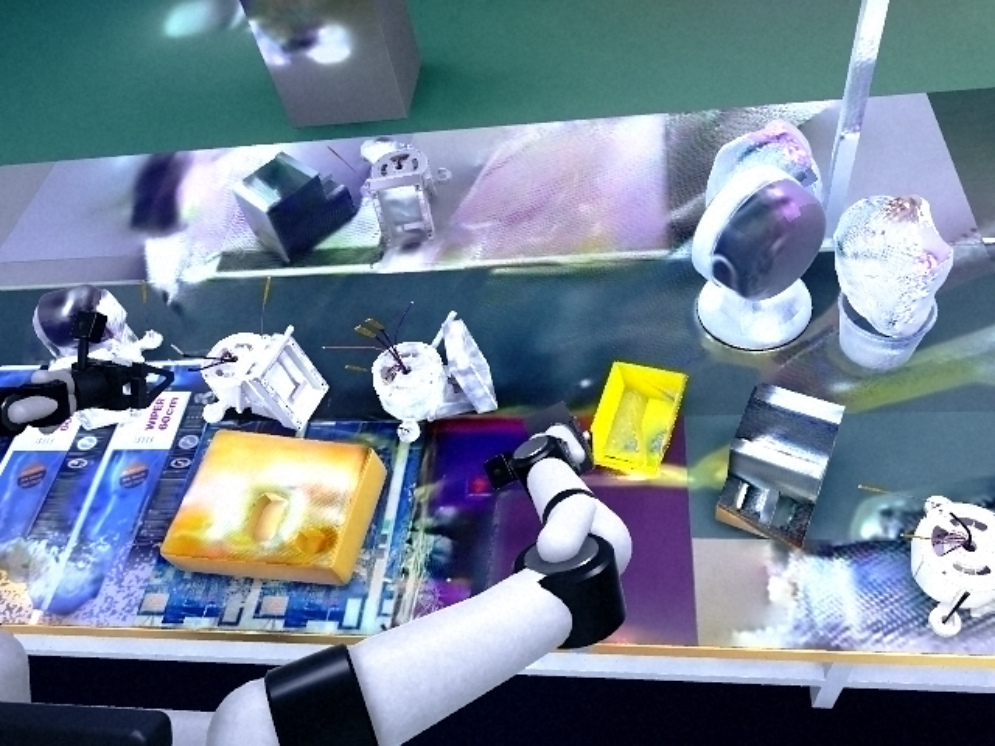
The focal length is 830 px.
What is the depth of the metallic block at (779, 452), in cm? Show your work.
Physical size ≈ 21.2 cm
Edges: (754, 532), (799, 393)
Size in the image = √((799 − 754)² + (532 − 393)²) = 146 px
Depth = focal length × physical size ÷ size in the image = 830 × 21.2 ÷ 146 = 120.5 cm
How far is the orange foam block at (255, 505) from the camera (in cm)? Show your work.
Physical size ≈ 30.6 cm
Edges: (183, 497), (371, 519)
Size in the image = √((371 − 183)² + (519 − 497)²) = 189 px
Depth = focal length × physical size ÷ size in the image = 830 × 30.6 ÷ 189 = 134.4 cm
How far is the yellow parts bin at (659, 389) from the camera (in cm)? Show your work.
Physical size ≈ 11.8 cm
Edges: (598, 407), (673, 428)
Size in the image = √((673 − 598)² + (428 − 407)²) = 78 px
Depth = focal length × physical size ÷ size in the image = 830 × 11.8 ÷ 78 = 125.6 cm
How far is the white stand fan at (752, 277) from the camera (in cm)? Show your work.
Physical size ≈ 30.8 cm
Edges: (740, 349), (771, 164)
Size in the image = √((771 − 740)² + (349 − 164)²) = 188 px
Depth = focal length × physical size ÷ size in the image = 830 × 30.8 ÷ 188 = 136.0 cm
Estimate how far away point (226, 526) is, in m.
1.28
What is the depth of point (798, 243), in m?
1.28
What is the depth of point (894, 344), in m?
1.28
